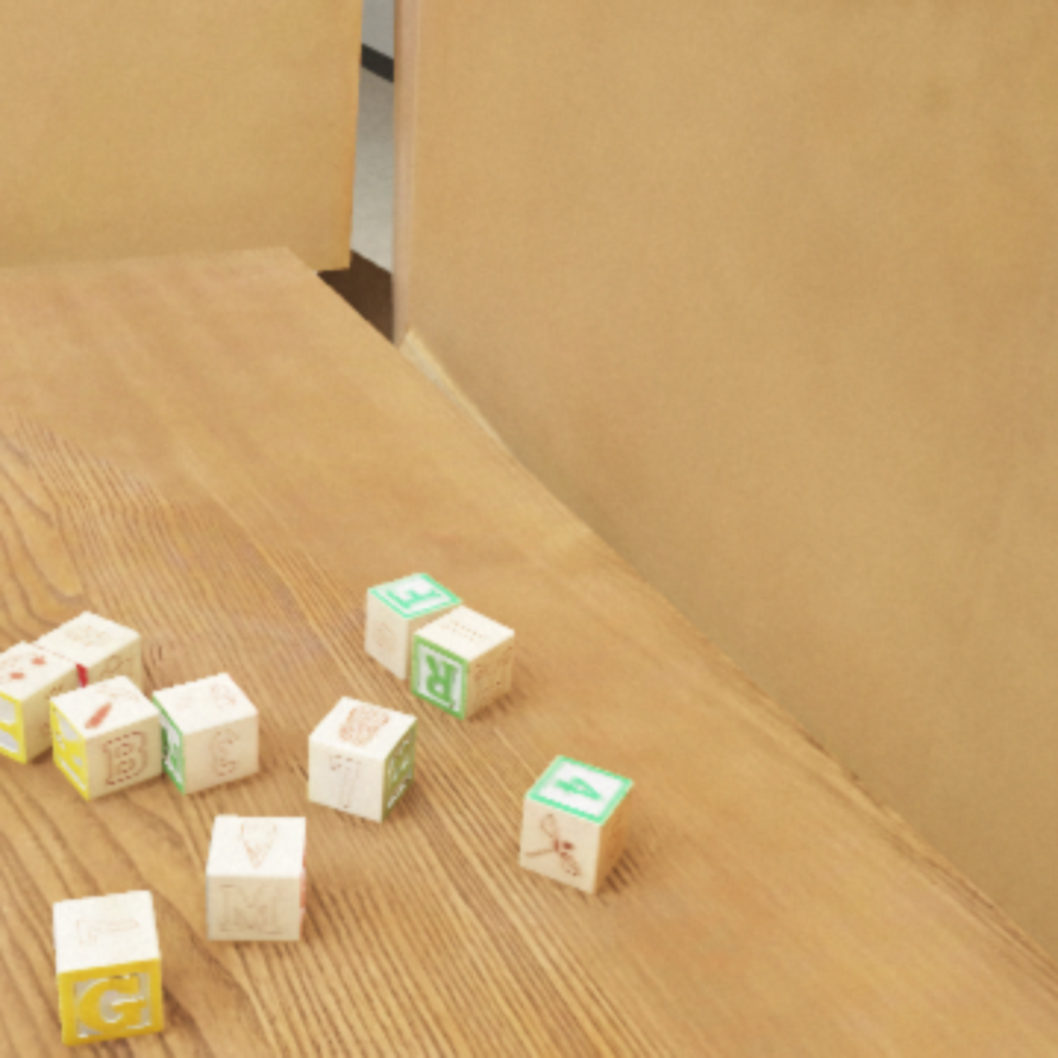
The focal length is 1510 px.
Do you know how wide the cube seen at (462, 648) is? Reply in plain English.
Around 4.8 cm across.
